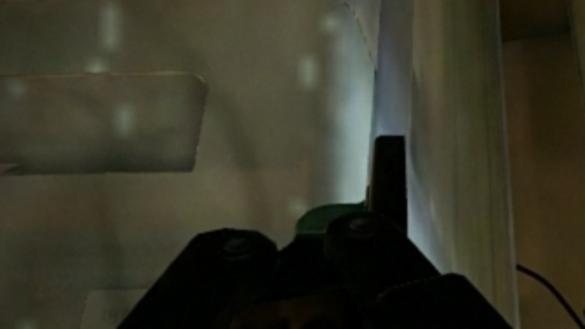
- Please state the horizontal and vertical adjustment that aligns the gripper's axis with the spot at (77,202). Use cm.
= left: 11.9, down: 2.8
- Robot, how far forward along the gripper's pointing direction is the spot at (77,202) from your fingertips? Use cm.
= 3.6
